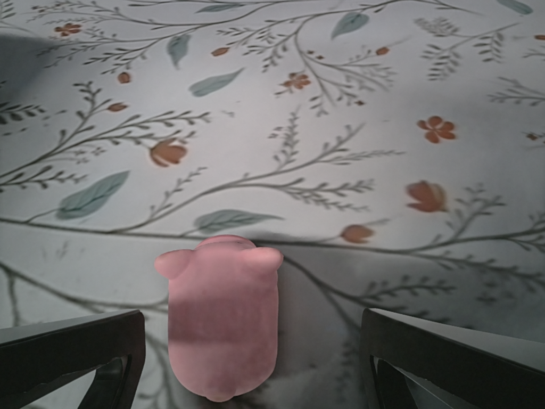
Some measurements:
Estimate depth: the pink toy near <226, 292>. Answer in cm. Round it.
The pink toy near <226, 292> lies at roughly 10 cm from the camera.
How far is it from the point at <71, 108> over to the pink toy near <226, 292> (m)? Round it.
From the point at <71, 108> to the pink toy near <226, 292> it is 0.14 m.
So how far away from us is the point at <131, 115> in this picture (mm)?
From the viewpoint of this photo, the point at <131, 115> is 187 mm away.
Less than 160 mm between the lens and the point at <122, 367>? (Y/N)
Y
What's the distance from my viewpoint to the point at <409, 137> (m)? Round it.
In camera coordinates, the point at <409, 137> has a depth of 0.17 m.
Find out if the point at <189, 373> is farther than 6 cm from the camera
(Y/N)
Y
